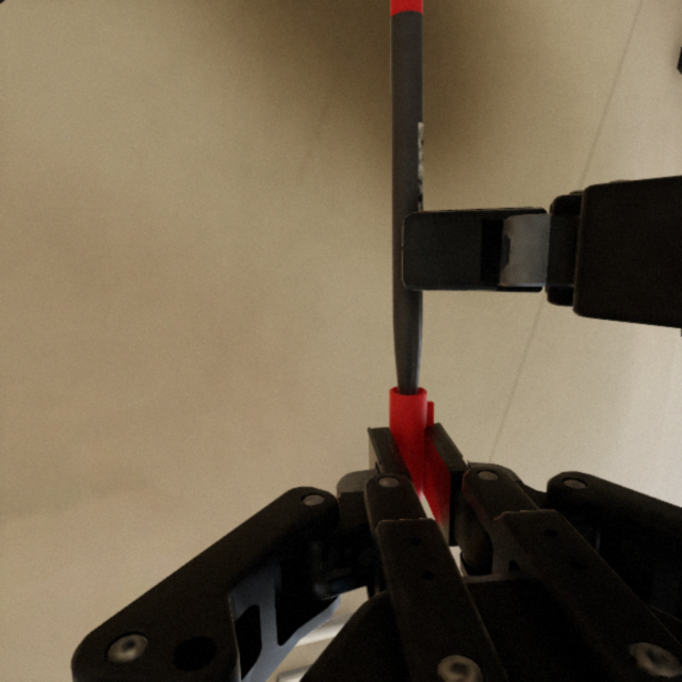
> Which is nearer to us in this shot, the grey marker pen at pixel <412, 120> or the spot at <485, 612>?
spot at <485, 612>
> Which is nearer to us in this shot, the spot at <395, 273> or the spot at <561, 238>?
spot at <561, 238>
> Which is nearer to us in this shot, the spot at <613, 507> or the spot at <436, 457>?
spot at <613, 507>
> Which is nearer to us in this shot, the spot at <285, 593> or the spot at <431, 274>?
spot at <285, 593>
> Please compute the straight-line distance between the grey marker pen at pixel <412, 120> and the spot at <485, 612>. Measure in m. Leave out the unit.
0.120
